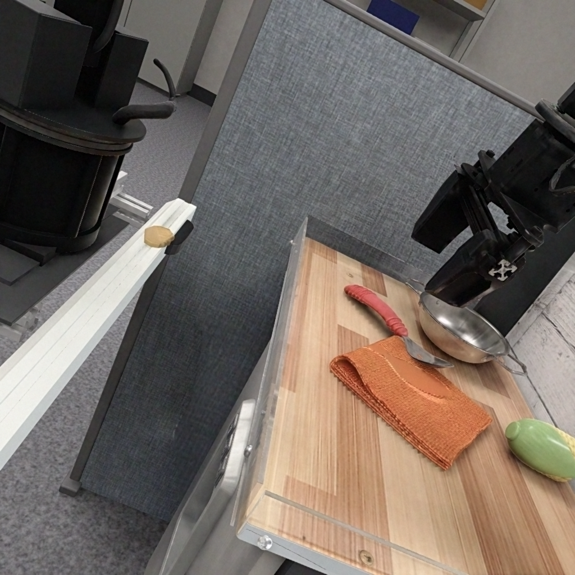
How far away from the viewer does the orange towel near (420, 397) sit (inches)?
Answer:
The orange towel near (420, 397) lies at roughly 14.9 inches from the camera.
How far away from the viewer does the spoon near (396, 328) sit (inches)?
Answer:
The spoon near (396, 328) lies at roughly 17.7 inches from the camera.
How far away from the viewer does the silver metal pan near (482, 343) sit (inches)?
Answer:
The silver metal pan near (482, 343) lies at roughly 20.4 inches from the camera.
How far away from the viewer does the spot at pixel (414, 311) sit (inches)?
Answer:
The spot at pixel (414, 311) lies at roughly 21.4 inches from the camera.
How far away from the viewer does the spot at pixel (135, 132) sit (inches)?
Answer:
The spot at pixel (135, 132) lies at roughly 12.3 inches from the camera.
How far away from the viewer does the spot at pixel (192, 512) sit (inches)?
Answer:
The spot at pixel (192, 512) lies at roughly 21.6 inches from the camera.
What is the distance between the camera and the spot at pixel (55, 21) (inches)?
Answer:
The depth at the spot at pixel (55, 21) is 9.7 inches.
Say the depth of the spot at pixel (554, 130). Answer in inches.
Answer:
As far as I can tell, the spot at pixel (554, 130) is 10.0 inches from the camera.
